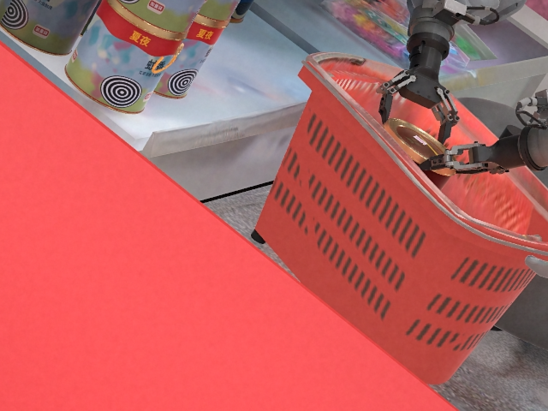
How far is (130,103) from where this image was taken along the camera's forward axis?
10.377ft

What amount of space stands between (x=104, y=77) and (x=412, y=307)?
0.586 meters

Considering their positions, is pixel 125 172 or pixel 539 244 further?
pixel 539 244

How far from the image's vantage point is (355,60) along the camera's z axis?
3.536 m

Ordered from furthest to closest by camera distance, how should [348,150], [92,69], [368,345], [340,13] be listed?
[340,13], [348,150], [92,69], [368,345]

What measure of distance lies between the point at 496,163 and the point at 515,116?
624 millimetres

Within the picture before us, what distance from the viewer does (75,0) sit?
124.90 inches

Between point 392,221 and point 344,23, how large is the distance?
845mm

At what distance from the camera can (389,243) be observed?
10.770 ft

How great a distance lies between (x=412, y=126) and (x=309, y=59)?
19.6 cm

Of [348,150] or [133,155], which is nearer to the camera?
[133,155]

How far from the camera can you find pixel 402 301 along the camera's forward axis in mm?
3265

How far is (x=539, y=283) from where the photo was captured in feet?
11.715

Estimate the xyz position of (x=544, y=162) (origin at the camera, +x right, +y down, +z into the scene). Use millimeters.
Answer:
(403, -65, 3215)

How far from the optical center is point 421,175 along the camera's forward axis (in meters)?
3.212

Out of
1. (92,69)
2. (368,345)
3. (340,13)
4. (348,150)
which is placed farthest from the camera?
(340,13)

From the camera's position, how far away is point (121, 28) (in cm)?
310.8

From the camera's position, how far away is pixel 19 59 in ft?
4.892

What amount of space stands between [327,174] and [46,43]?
0.501 m

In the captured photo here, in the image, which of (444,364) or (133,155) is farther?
(444,364)

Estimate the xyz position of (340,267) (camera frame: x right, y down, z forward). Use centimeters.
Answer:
(10.4, 9.7, 336.9)

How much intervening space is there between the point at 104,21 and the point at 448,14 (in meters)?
0.633

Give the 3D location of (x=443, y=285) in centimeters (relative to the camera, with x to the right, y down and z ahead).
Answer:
(25.5, 12.1, 325.2)
